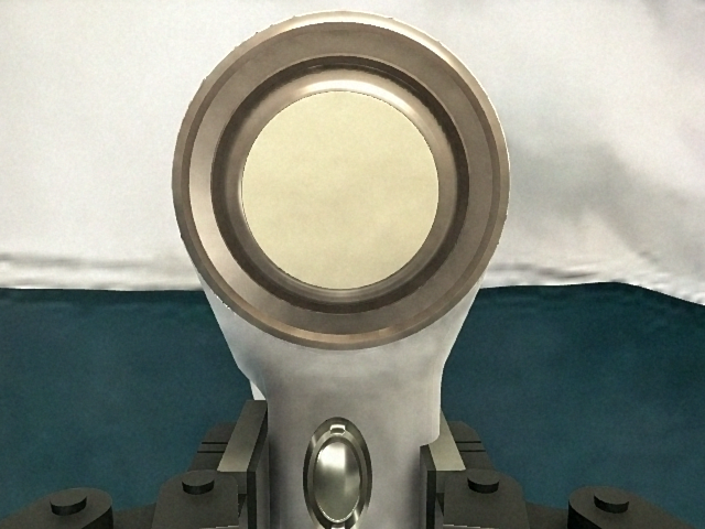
1. please estimate depth for the white handheld appliance at (291,235)
Give it in cm. A rough figure will do. Write numbers in words.
ten centimetres
2. What's the distance to pixel (653,77) from the camera position? Give it in cm. A rough figure will do. Write numbers in words.
twenty-five centimetres
3. between pixel (246,366) and pixel (413,45) which is further from camera
pixel (246,366)
